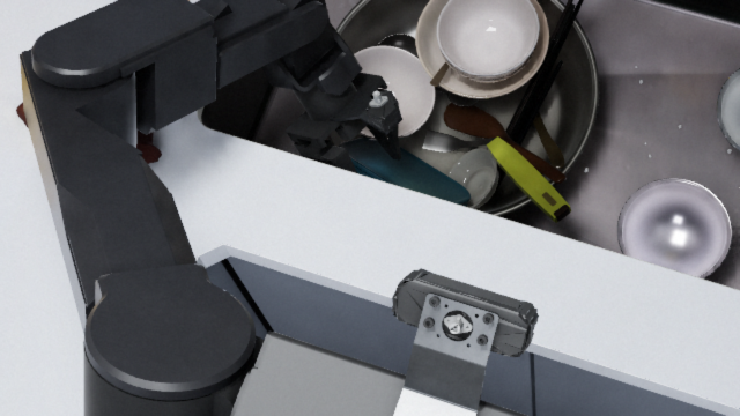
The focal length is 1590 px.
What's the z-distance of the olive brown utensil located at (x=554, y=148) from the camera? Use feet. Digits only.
5.6
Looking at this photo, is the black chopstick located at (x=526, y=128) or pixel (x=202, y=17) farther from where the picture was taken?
black chopstick located at (x=526, y=128)
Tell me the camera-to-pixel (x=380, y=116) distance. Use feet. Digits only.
5.2
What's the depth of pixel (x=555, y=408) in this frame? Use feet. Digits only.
6.2
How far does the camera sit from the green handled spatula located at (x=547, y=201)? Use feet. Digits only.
5.5
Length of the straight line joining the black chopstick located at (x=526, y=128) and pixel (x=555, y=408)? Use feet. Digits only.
1.1
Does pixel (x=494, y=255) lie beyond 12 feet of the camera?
no
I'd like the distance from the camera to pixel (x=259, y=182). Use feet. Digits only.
5.3
